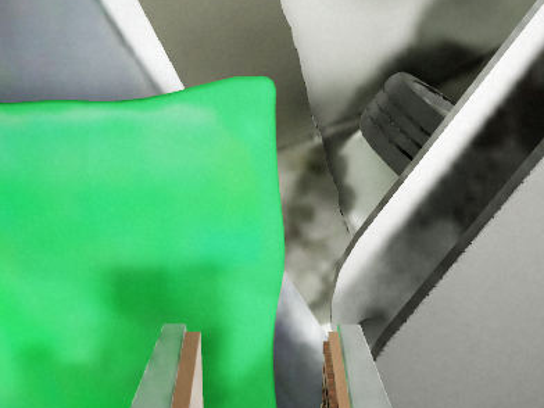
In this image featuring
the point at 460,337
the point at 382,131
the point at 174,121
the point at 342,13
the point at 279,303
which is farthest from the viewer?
the point at 342,13

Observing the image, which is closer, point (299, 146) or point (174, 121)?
point (174, 121)

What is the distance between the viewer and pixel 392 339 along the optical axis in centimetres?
31.1

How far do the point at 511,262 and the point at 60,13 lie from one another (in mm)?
183

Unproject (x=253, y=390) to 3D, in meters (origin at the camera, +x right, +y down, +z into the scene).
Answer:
(-0.005, 0.048, 0.217)

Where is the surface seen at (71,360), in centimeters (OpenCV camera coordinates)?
(-4.8, 3.8, 20.4)

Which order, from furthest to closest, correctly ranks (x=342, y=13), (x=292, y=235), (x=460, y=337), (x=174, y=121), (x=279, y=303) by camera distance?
(x=292, y=235)
(x=342, y=13)
(x=460, y=337)
(x=279, y=303)
(x=174, y=121)

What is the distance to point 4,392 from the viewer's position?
21.2 centimetres

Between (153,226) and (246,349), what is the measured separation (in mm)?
42

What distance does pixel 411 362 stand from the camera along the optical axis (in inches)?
12.38

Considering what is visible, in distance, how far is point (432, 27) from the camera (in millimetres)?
654

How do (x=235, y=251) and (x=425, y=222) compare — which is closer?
(x=235, y=251)

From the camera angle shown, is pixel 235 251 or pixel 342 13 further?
pixel 342 13

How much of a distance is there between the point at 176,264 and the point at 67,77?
0.05m

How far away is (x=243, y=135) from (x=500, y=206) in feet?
0.45

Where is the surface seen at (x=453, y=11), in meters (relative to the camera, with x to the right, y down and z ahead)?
(0.137, -0.145, 0.650)

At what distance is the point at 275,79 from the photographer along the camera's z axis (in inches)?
25.86

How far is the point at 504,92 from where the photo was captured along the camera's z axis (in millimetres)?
377

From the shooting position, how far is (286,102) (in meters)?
0.66

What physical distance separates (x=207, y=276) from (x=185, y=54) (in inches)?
18.63

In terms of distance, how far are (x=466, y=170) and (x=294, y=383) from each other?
0.19 m

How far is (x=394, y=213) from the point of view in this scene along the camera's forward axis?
397 mm

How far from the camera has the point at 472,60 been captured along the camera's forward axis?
66.3cm
